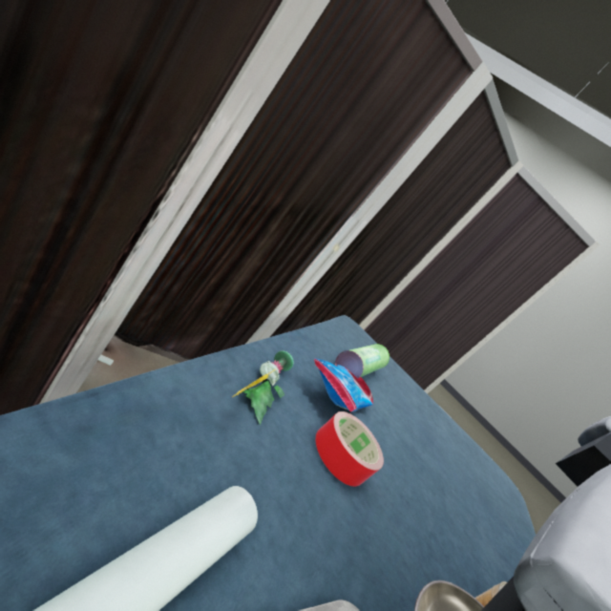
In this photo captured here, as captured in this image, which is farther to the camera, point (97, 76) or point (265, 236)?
point (265, 236)

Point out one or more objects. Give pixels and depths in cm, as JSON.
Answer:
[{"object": "green cylindrical can", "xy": [366, 358], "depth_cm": 76.1}, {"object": "red tape roll", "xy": [347, 473], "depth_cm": 48.9}, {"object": "flower ornament", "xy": [260, 397], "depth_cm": 50.4}, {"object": "white roll", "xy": [183, 560], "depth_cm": 24.9}, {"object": "blue snack bag", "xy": [333, 378], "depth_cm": 59.5}]

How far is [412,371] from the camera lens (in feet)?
5.512

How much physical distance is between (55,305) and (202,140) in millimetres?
301

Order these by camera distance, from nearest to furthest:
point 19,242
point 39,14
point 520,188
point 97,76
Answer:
1. point 39,14
2. point 97,76
3. point 19,242
4. point 520,188

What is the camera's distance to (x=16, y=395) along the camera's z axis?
54.1 cm

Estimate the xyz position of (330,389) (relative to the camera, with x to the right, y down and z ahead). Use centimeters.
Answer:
(4.5, 15.0, 61.0)

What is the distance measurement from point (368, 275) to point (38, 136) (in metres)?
1.123

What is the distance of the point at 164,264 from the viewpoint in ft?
3.479

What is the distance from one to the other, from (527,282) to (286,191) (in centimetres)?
114.3

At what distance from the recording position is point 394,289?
1.507m

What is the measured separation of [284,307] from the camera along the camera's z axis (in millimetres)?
1240

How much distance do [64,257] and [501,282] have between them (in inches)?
61.57

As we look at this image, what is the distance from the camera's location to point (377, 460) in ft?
1.692

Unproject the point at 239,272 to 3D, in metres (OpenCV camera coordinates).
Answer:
(-0.218, -0.108, 1.131)

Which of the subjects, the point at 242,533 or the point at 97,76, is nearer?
the point at 242,533

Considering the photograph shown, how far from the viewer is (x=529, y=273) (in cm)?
147.0

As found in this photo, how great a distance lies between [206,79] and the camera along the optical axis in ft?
1.233
